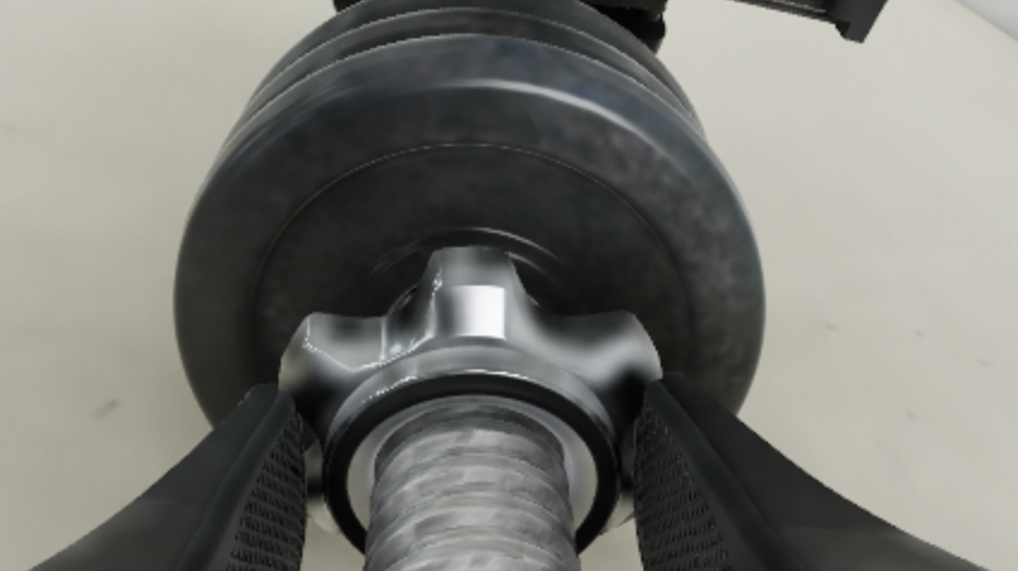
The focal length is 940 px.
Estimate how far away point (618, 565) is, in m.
0.182
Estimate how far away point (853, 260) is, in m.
0.298
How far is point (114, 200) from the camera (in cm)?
24.4
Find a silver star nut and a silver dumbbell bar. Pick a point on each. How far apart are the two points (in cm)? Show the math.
Silver star nut: pixel (452, 317), depth ≈ 11.2 cm
Silver dumbbell bar: pixel (505, 545), depth ≈ 9.4 cm
Offset across the image ≈ 2.2 cm
Depth offset = 11.2 − 9.4 = 1.8 cm
Distance = √(offset across the image² + depth offset²) = √(2.2² + 1.8²) = 2.8 cm
